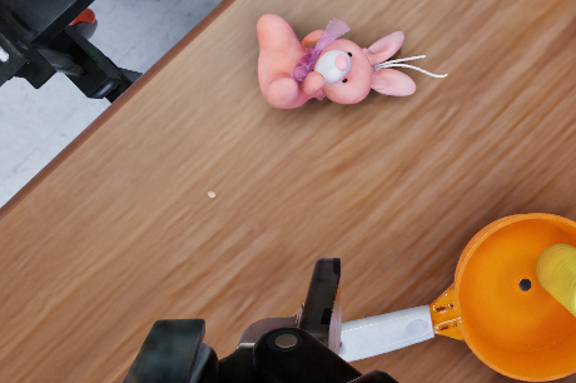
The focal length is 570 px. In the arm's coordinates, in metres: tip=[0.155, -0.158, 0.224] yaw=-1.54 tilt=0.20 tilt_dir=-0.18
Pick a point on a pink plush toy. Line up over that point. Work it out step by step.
Pink plush toy: at (314, 70)
Where the gripper would land: (427, 196)
Offset right in the picture ≈ -0.063 m
Offset up in the picture ≈ 0.068 m
Picture right, in the arm's axes = (cos(yaw), sin(yaw)) = (cos(-1.54), sin(-1.54)) = (0.031, -1.000)
Picture up, in the arm's axes = (-sin(yaw), cos(yaw)) = (1.000, 0.031)
Move = offset right * picture right + offset up * picture up = -0.063 * (0.031, -1.000) + 0.068 * (1.000, 0.031) = (0.066, 0.065) m
New position = tip + move = (0.155, -0.158) + (0.066, 0.065) = (0.221, -0.093) m
Distance to move = sqrt(0.066^2 + 0.065^2) = 0.093 m
Already lined up (within 0.02 m)? 0.093 >= 0.02, so no
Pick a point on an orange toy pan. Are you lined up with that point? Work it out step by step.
Orange toy pan: at (495, 269)
Where the gripper would land: (427, 196)
Offset right in the picture ≈ 0.039 m
Offset up in the picture ≈ -0.041 m
Picture right, in the arm's axes = (cos(yaw), sin(yaw)) = (cos(-1.54), sin(-1.54)) = (0.031, -1.000)
Picture up, in the arm's axes = (-sin(yaw), cos(yaw)) = (1.000, 0.031)
Move = offset right * picture right + offset up * picture up = 0.039 * (0.031, -1.000) + (-0.041) * (1.000, 0.031) = (-0.040, -0.040) m
New position = tip + move = (0.155, -0.158) + (-0.040, -0.040) = (0.115, -0.198) m
Distance to move = sqrt((-0.040)^2 + (-0.040)^2) = 0.057 m
Lined up (within 0.02 m)? 0.057 >= 0.02, so no
